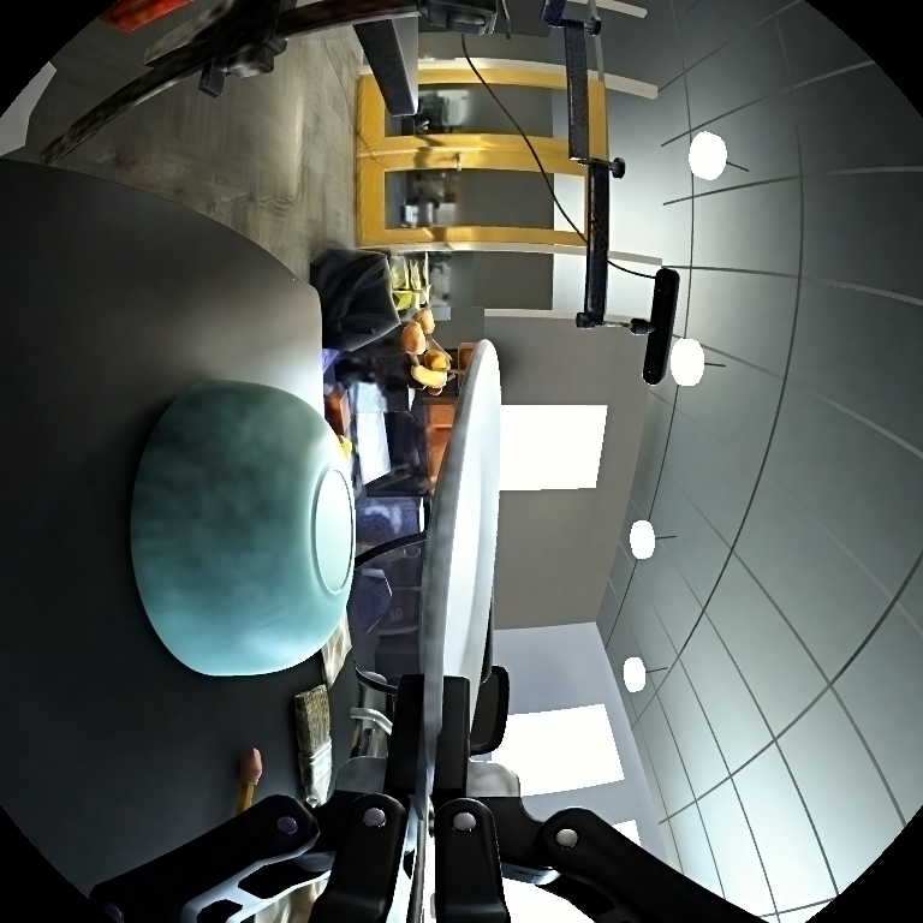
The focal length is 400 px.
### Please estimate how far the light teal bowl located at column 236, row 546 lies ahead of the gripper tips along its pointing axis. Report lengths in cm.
about 4.1cm

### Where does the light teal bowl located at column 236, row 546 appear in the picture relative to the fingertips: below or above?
above

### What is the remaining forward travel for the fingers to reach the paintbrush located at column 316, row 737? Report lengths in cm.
about 9.9cm

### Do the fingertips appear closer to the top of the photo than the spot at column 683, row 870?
yes

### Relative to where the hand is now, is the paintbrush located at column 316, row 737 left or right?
left

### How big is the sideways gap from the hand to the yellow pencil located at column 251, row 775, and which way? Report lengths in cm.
left: 11.4cm

